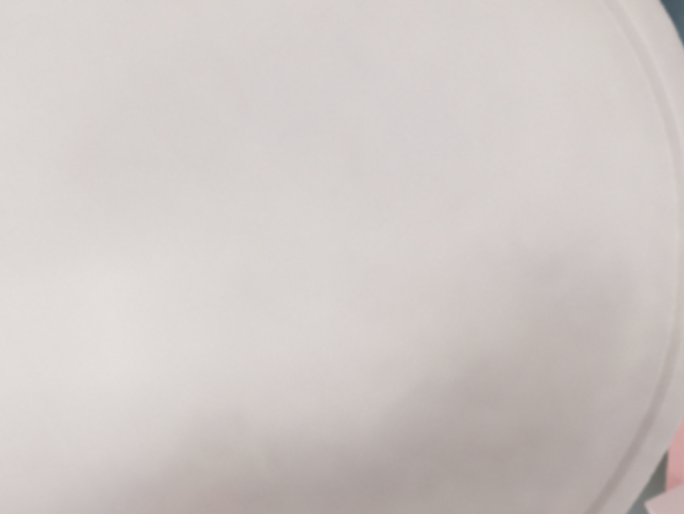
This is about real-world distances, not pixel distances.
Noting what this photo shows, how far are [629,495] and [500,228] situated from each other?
0.116ft

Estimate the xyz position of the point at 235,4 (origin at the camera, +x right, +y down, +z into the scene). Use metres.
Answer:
(-0.011, -0.025, 0.065)

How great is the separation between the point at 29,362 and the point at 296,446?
0.031 metres

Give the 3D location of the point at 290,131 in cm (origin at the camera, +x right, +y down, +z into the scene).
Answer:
(-0.5, -1.3, 6.9)

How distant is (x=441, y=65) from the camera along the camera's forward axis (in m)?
0.070

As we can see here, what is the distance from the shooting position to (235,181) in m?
0.069

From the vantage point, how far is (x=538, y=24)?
0.232 feet

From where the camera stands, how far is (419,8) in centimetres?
6.8

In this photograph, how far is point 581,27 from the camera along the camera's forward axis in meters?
0.072

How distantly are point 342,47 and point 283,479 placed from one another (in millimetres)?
48

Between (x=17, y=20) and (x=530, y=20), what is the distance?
0.050 meters

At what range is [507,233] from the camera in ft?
0.247

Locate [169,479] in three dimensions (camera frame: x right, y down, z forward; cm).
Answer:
(-2.0, 2.6, 7.6)

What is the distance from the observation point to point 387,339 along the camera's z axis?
7.6 cm

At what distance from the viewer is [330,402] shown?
77mm

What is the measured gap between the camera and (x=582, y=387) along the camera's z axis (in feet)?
0.266
